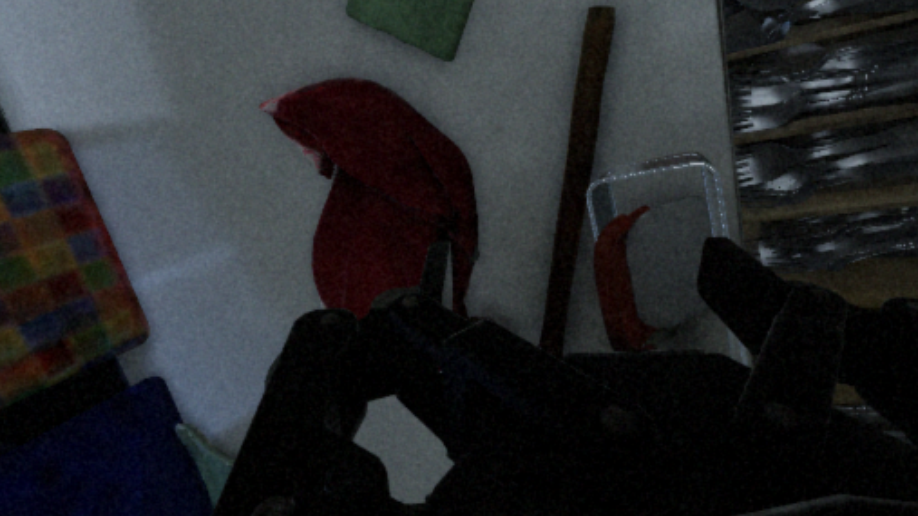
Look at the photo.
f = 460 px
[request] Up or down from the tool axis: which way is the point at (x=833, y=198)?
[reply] down
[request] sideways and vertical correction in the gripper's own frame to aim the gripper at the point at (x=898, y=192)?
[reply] right by 0.303 meters, down by 0.041 meters
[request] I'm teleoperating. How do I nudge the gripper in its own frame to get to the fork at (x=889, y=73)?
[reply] right by 0.269 meters, up by 0.049 meters, forward by 0.193 meters
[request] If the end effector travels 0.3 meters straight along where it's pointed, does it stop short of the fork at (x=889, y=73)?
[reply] no
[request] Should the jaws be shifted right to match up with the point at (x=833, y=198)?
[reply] yes
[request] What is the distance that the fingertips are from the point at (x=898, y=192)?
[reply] about 0.360 meters
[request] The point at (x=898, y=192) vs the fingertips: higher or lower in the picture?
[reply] higher
